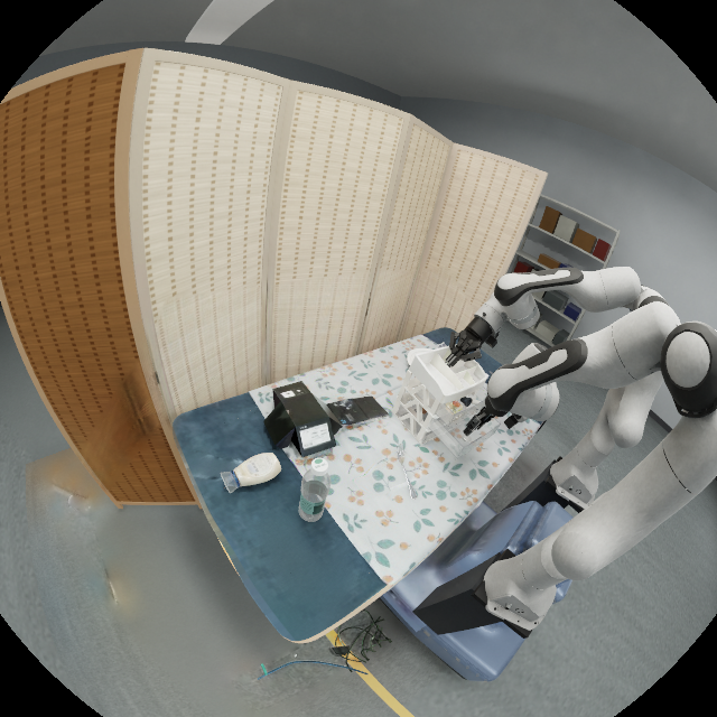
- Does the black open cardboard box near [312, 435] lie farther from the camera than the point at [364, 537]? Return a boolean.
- True
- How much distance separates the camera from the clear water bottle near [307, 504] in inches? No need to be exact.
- About 23 in from the camera.
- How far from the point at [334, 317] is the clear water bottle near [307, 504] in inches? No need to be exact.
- Straight line: 35 in.
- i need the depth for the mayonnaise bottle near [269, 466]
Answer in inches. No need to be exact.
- Looks like 28 in.
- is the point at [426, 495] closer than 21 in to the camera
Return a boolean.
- False
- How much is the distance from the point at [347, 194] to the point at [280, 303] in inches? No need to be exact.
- roughly 19 in
